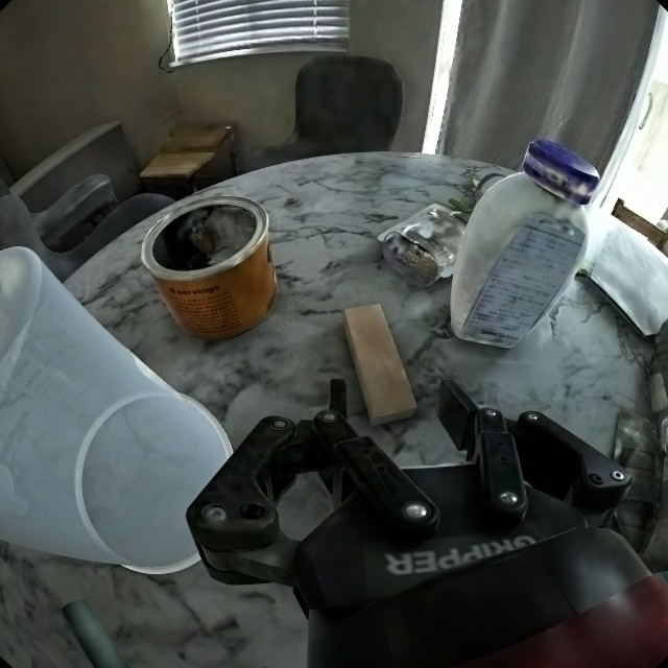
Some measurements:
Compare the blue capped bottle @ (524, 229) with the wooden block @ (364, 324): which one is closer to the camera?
In this photo, of the blue capped bottle @ (524, 229) and the wooden block @ (364, 324), the one closer to the camera is the blue capped bottle.
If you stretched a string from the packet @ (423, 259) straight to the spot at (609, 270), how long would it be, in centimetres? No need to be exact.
The straight-line distance between the packet @ (423, 259) and the spot at (609, 270) is 22 cm.
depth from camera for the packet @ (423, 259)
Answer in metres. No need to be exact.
Seen from the camera, the packet @ (423, 259) lies at a depth of 0.24 m.
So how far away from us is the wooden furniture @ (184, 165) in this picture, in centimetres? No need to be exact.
Looking through the camera, the wooden furniture @ (184, 165) is about 131 cm away.
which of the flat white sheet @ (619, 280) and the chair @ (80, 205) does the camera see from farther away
Of the two, the flat white sheet @ (619, 280) and the chair @ (80, 205), the farther is the chair.
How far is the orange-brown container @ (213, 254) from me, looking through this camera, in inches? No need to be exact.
Measured from the camera, the orange-brown container @ (213, 254) is 9 in away.
